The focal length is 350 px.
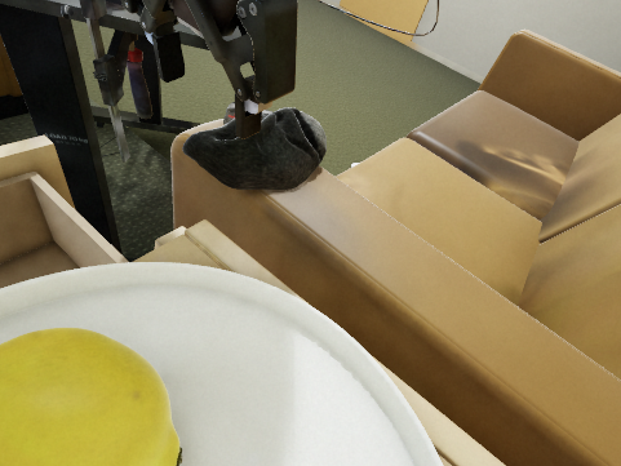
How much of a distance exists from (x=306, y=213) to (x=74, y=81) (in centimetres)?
49.3

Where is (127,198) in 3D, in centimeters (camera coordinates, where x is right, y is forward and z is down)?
(-62.7, 119.9, -11.9)

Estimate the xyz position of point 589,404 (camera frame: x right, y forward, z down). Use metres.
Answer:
(0.218, 0.266, 0.134)

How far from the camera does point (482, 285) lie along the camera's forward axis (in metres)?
0.33

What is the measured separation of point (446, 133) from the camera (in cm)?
112.3

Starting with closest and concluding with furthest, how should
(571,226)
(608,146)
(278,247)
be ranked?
(278,247) → (571,226) → (608,146)

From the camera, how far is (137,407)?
0.359 feet

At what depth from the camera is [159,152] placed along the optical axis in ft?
4.70

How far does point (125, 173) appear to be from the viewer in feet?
4.20

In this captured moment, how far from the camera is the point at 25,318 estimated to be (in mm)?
167

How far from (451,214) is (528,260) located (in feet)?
0.67

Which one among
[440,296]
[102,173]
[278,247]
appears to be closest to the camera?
[440,296]

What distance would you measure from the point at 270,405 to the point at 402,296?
161 millimetres

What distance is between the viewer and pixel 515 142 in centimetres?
119.8

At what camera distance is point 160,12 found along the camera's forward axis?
0.786 feet

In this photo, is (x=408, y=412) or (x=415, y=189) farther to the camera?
(x=415, y=189)

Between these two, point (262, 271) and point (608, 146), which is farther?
point (608, 146)

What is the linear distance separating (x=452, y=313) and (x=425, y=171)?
0.71 metres

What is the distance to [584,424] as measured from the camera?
9.98 inches

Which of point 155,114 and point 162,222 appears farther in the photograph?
point 155,114

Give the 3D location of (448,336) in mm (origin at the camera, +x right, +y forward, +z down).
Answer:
(112, 277, 83)

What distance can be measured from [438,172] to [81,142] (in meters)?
0.83

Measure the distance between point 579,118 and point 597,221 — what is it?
0.96m
